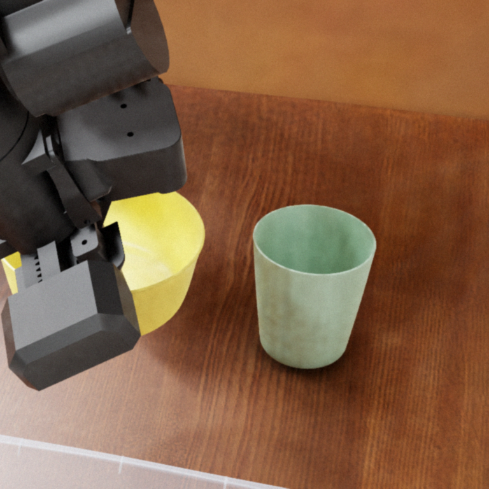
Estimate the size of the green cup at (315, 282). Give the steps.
True size ≈ 10.3 cm
Edge pixels: (312, 205), (320, 367)
Apparent size = √((320 - 312)² + (367 - 205)²) = 162 px
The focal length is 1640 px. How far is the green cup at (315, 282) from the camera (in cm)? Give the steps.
Depth = focal length × true size / apparent size = 1640 × 10.3 / 162 = 104.3 cm
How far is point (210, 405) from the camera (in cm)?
100.8
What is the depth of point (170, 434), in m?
0.98
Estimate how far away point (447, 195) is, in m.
1.21
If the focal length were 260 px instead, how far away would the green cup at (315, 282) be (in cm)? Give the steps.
Depth = focal length × true size / apparent size = 260 × 10.3 / 162 = 16.5 cm
